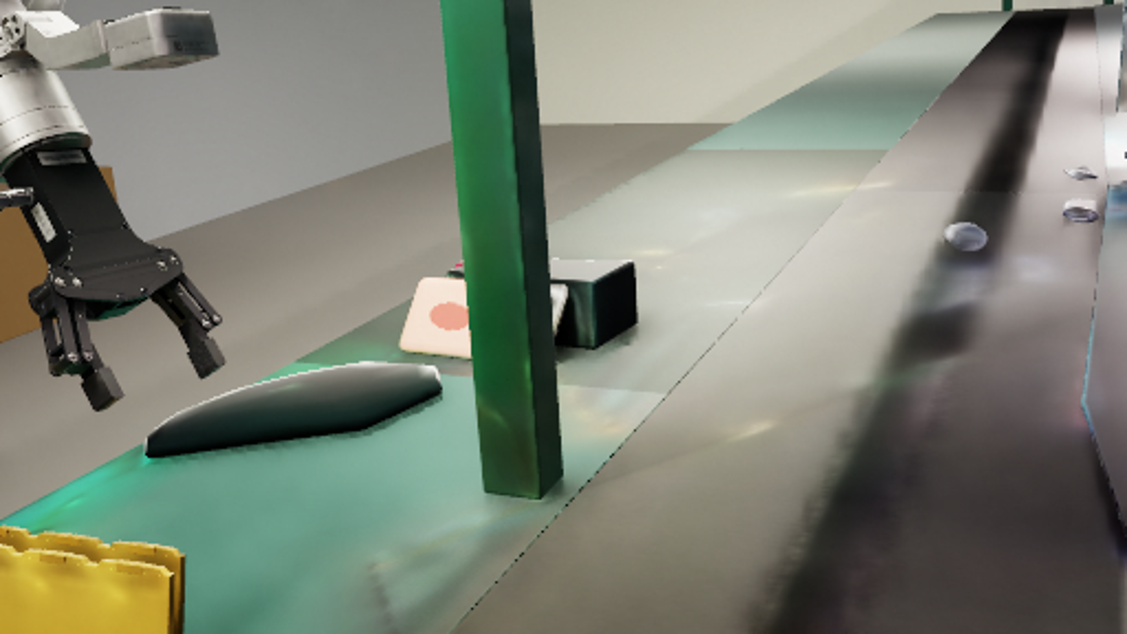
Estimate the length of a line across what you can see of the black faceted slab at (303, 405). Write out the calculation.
True size ≈ 25.2 cm
Endpoints: (150, 431), (439, 383)
Apparent size = √((439 − 150)² + (431 − 383)²) = 293 px
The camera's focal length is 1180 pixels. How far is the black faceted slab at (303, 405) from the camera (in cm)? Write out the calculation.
Depth = focal length × true size ÷ apparent size = 1180 × 25.2 ÷ 293 = 101.5 cm
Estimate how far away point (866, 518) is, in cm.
80.3
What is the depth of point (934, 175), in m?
1.968
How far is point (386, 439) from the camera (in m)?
0.994
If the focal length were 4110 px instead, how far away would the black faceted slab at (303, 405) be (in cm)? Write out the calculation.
Depth = focal length × true size ÷ apparent size = 4110 × 25.2 ÷ 293 = 353.5 cm
